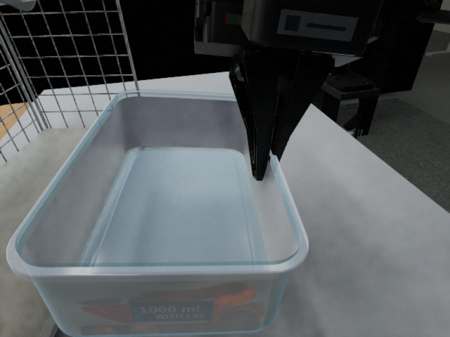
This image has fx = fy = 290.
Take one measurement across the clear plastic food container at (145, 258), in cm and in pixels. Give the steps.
Actual size ≈ 12.3 cm
Opposite edges: (29, 213), (298, 213)
Size in the image = 298 − 29 = 269 px
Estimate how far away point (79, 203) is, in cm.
17.0
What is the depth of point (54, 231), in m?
0.141
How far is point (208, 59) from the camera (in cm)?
133.0
